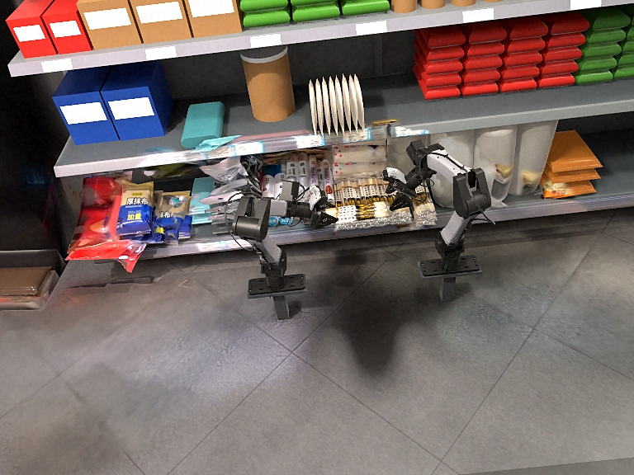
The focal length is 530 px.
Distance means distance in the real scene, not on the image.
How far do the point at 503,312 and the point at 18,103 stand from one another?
2.006 m

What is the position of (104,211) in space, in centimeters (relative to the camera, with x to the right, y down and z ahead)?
(-83.1, -10.2, 205.3)

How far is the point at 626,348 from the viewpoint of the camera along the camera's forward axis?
1767mm

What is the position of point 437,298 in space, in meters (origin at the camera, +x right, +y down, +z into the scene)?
(0.459, 0.233, 1.993)

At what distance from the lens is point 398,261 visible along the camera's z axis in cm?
215.0

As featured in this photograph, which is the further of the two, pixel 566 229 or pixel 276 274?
pixel 566 229

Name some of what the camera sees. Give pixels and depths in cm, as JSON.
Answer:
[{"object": "orange bag", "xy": [577, 152], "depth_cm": 205.3}, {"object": "teal pack", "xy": [204, 115], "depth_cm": 193.2}]

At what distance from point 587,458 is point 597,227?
102.2cm

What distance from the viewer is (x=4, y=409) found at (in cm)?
182.8

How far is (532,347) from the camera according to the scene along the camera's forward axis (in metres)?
1.804

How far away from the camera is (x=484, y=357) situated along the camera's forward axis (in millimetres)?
1794

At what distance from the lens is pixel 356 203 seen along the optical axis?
2039 millimetres

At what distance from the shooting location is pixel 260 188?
2.126 m

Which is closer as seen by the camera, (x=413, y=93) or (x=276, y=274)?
(x=276, y=274)

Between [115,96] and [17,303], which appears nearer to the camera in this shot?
[115,96]

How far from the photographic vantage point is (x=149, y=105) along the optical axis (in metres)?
1.852

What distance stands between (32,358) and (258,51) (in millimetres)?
1408

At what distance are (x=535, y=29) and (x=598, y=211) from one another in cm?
89.9
